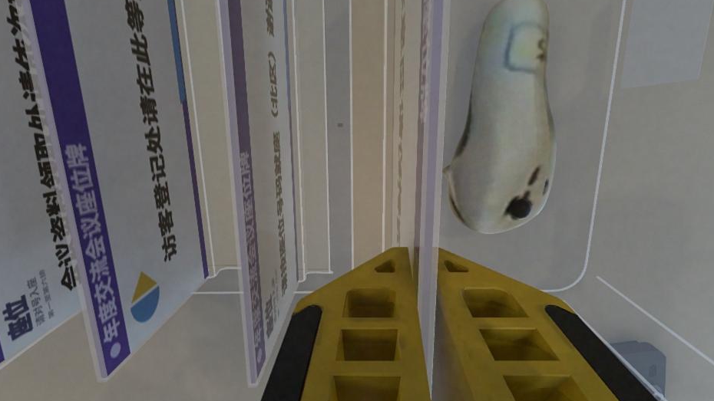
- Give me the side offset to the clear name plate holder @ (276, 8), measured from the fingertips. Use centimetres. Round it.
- Something like 6 cm to the left.
